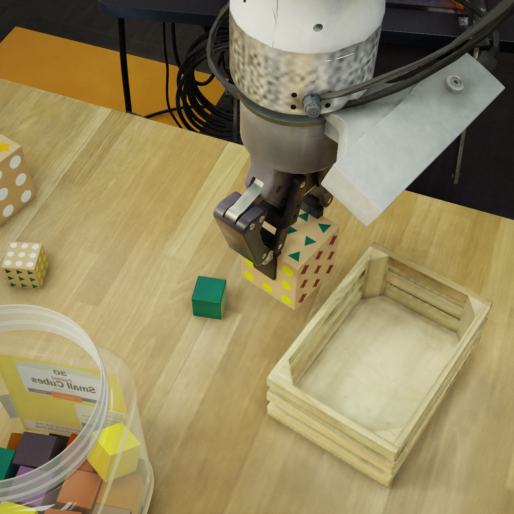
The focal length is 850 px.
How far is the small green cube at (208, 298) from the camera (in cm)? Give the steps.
Actual size ≈ 3.5 cm
Edges: (206, 317), (212, 277)
Apparent size = √((212 − 206)² + (317 − 277)²) = 40 px
Distance = focal length × actual size / apparent size = 850 × 3.5 / 40 = 74.4 cm
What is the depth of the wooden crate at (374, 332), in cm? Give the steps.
Actual size ≈ 16.9 cm
Edges: (318, 446), (429, 269)
Apparent size = √((429 − 318)² + (446 − 269)²) = 209 px
Distance = focal length × actual size / apparent size = 850 × 16.9 / 209 = 68.7 cm
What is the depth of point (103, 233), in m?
0.79
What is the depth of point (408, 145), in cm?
47.9
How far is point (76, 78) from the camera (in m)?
2.04
